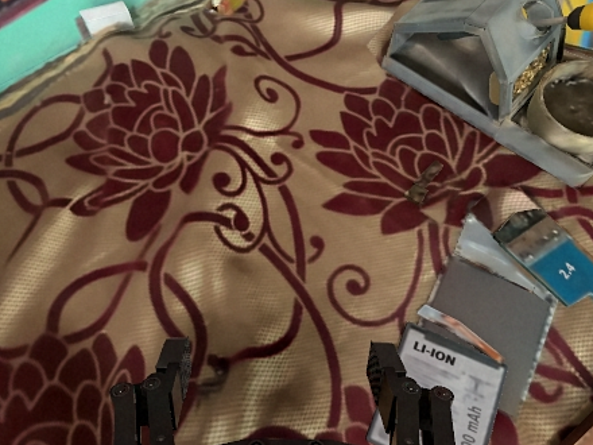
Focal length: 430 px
<question>Compute the depth difference, the grey soldering iron stand at pixel <458, 77> minus the grey rectangular sheet at pixel <472, 290>.
A: 6.3 cm
B: 4.0 cm
C: 10.0 cm
D: 2.5 cm</question>
<answer>A</answer>
<question>Camera-to-blue circuit board at pixel <539, 256> range?
A: 13.3 cm
B: 2.8 cm
C: 6.1 cm
D: 29.1 cm</question>
<answer>D</answer>
<question>Guess how far the spot at <171, 229> is from the lens.
A: 59.5 cm
B: 28.9 cm</question>
<answer>B</answer>
<question>I want to know how far the spot at <103, 193> is from the camera.
A: 31.2 cm
B: 17.2 cm
C: 9.5 cm</question>
<answer>A</answer>
<question>Distance of the spot at <427, 304> from the lens?
A: 10.9 cm
B: 17.4 cm
C: 27.9 cm
D: 6.8 cm</question>
<answer>C</answer>
